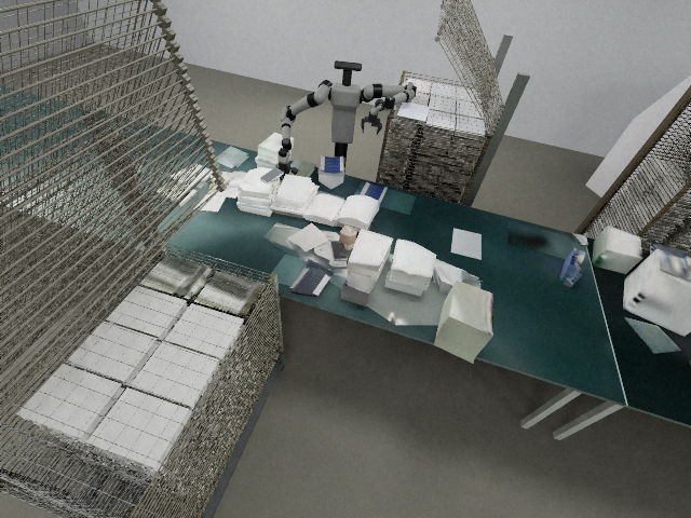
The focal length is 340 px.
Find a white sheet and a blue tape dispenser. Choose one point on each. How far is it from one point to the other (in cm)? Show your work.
White sheet: pixel (460, 241), depth ≈ 216.3 cm
Blue tape dispenser: pixel (572, 260), depth ≈ 199.6 cm
Difference across the image ≈ 61.2 cm
Depth difference = 216.3 − 199.6 = 16.7 cm
Total distance = √(difference across the image² + depth difference²) = √(61.2² + 16.7²) = 63.4 cm
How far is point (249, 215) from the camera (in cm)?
215.5
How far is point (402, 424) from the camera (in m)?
2.107
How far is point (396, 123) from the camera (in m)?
2.226
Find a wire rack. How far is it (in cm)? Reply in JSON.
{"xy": [446, 144], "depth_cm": 221.2}
